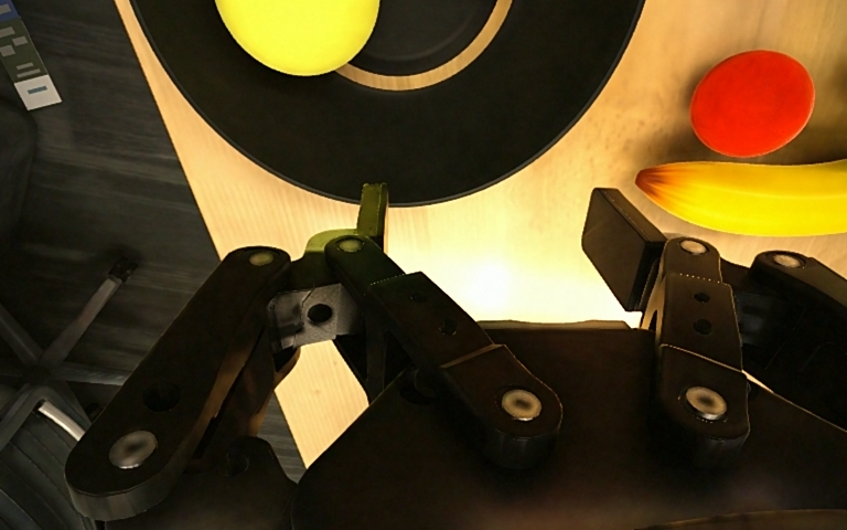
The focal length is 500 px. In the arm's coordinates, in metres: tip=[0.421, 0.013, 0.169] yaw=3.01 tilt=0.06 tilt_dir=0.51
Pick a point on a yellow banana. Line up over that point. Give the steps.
Yellow banana: pixel (822, 188)
Spot straight below the gripper: (464, 137)
Error right in the image ~ 0.172 m
Error up in the image ~ -0.018 m
Image right, in the arm's axes = (cos(yaw), sin(yaw)) = (cos(3.01), sin(3.01)) = (-0.991, 0.131)
Image up, in the arm's axes = (-sin(yaw), cos(yaw)) = (-0.131, -0.991)
Move = error right * image right + error up * image up = 0.172 * (-0.991, 0.131) + (-0.018) * (-0.131, -0.991) = (-0.168, 0.040) m
Target = tip + move = (0.421, 0.013) + (-0.168, 0.040) = (0.253, 0.053) m
Distance to move = sqrt((-0.168)**2 + 0.040**2) = 0.173 m
Lined up to begin with (within 0.02 m)? 0.173 >= 0.02, so no
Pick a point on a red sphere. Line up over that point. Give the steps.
Red sphere: pixel (724, 109)
Spot straight below the gripper: (464, 137)
Error right in the image ~ 0.109 m
Error up in the image ~ 0.018 m
Image right, in the arm's axes = (cos(yaw), sin(yaw)) = (cos(3.01), sin(3.01)) = (-0.991, 0.131)
Image up, in the arm's axes = (-sin(yaw), cos(yaw)) = (-0.131, -0.991)
Move = error right * image right + error up * image up = 0.109 * (-0.991, 0.131) + 0.018 * (-0.131, -0.991) = (-0.110, -0.004) m
Target = tip + move = (0.421, 0.013) + (-0.110, -0.004) = (0.311, 0.009) m
Distance to move = sqrt((-0.110)**2 + (-0.004)**2) = 0.110 m
Lined up to begin with (within 0.02 m)? 0.110 >= 0.02, so no
